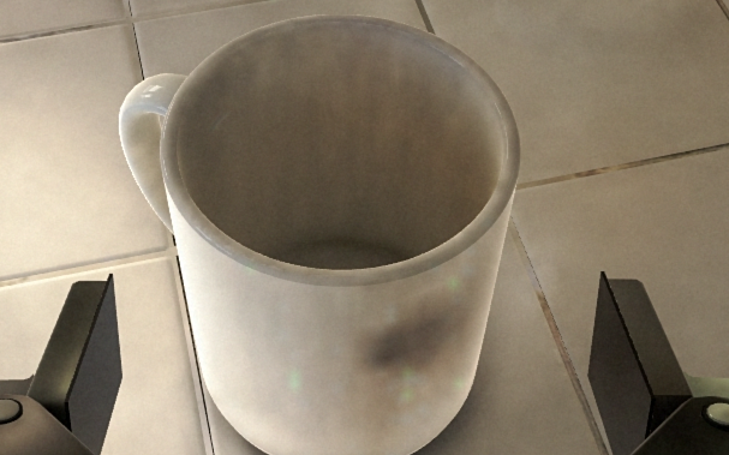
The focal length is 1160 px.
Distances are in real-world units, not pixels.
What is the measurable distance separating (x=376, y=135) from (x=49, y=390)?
17.3cm

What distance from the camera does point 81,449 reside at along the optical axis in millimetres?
151

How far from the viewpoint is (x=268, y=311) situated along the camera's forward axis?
10.28 inches

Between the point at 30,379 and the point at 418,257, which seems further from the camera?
the point at 418,257

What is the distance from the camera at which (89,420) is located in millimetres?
180

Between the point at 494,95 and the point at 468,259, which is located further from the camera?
the point at 494,95

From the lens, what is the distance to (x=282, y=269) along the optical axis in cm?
24.7

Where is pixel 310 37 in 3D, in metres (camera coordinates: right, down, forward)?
(-0.014, -0.049, 0.297)

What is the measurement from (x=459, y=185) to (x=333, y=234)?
0.060 m

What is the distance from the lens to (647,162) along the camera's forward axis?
0.400 metres

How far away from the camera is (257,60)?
296mm

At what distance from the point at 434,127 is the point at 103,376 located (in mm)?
145

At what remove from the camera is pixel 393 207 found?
0.348 meters

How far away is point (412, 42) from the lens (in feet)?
0.963

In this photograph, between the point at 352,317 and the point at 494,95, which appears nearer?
the point at 352,317

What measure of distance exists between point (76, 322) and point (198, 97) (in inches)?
4.34

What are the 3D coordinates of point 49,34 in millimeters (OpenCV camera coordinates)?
(-118, -73, 433)
